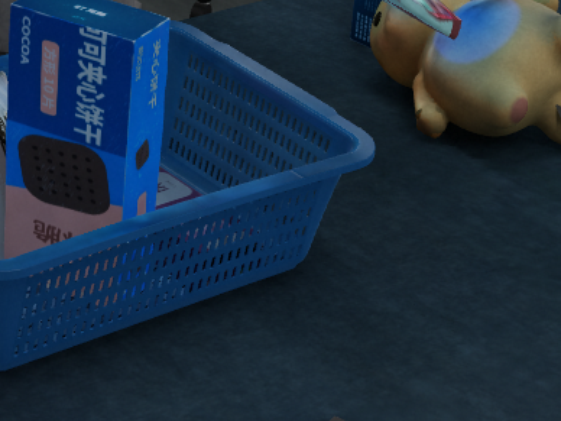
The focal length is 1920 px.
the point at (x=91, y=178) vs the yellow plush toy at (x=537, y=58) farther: The yellow plush toy at (x=537, y=58)
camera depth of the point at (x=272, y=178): 1.30 m
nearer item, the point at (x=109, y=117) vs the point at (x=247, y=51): The point at (x=109, y=117)
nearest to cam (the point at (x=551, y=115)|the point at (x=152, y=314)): The point at (x=152, y=314)
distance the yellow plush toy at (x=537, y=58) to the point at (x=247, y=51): 0.29 m
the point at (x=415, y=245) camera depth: 1.46 m
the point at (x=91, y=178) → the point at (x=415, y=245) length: 0.29 m
